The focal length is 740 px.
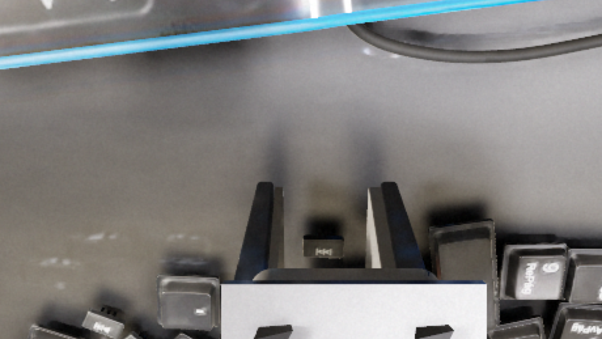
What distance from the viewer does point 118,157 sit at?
200 mm

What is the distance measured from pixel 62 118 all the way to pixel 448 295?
14.6cm

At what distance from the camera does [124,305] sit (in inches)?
8.75

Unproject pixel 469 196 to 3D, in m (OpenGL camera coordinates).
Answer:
(0.047, -0.008, -0.205)

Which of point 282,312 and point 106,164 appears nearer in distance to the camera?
point 282,312

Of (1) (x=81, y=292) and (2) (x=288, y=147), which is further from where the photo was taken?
(1) (x=81, y=292)

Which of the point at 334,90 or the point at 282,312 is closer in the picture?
the point at 282,312

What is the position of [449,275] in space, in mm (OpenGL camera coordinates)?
(41, -30, -206)

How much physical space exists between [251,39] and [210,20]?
0.03 metres

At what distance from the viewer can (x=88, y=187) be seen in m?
0.20

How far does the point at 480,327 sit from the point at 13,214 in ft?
0.54

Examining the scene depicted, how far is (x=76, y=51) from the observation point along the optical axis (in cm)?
15.9

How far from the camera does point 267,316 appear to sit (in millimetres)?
75

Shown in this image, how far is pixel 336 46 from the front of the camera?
0.610 ft

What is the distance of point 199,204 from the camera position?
207 mm

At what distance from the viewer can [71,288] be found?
220 millimetres

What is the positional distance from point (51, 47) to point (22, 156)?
5.2 cm
